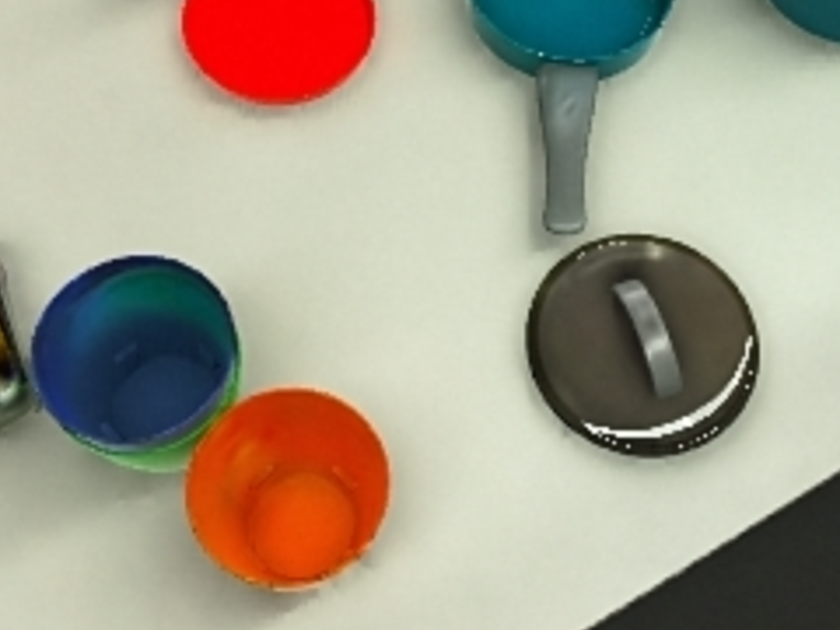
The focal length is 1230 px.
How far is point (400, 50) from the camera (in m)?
0.662
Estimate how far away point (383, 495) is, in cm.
48.8
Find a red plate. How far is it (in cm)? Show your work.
Position in the image: (239, 8)
Edges: (182, 22), (373, 22)
Size in the image = 373 − 182 = 191 px
True size ≈ 10.0 cm
Distance from the camera = focal length × true size / size in the image = 1230 × 10.0 / 191 = 64.4 cm
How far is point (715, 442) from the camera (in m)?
0.581
